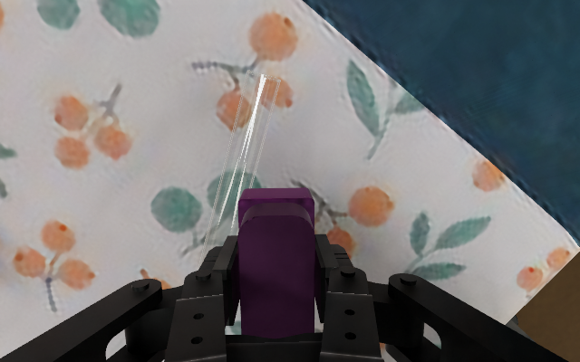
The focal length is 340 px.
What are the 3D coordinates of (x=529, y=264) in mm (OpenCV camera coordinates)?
(167, 58, 237)

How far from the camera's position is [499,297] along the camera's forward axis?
242 mm

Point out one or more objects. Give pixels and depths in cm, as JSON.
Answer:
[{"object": "purple block", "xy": [263, 294], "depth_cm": 12.6}]

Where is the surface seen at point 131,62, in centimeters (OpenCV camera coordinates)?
(-9.3, -7.0, 20.0)

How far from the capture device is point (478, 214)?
22.8cm

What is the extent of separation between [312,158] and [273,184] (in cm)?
3.0

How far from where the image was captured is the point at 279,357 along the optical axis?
7.6 centimetres

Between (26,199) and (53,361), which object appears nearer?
(53,361)

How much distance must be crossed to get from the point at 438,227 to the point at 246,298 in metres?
0.155

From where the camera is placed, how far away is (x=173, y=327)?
7.7cm

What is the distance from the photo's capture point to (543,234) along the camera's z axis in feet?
0.763

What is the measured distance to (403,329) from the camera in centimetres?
10.4

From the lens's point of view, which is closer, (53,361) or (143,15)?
(53,361)

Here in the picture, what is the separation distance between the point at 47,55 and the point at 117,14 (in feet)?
0.158

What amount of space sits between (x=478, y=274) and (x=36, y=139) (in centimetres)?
30.2

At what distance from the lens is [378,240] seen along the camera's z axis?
0.752ft

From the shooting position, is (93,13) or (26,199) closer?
(93,13)

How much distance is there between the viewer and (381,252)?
231 millimetres
